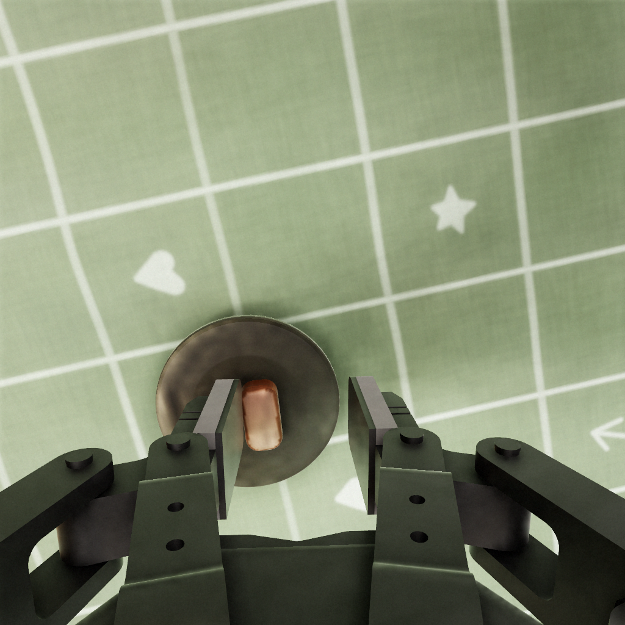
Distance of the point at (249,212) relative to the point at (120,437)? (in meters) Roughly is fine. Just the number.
0.09
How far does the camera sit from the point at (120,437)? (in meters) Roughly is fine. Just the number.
0.18
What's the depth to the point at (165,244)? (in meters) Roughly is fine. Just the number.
0.17
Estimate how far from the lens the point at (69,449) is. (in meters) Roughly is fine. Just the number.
0.18
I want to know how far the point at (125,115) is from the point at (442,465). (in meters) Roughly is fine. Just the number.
0.13
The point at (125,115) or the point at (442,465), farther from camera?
point at (125,115)
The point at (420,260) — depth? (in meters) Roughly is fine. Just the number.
0.18
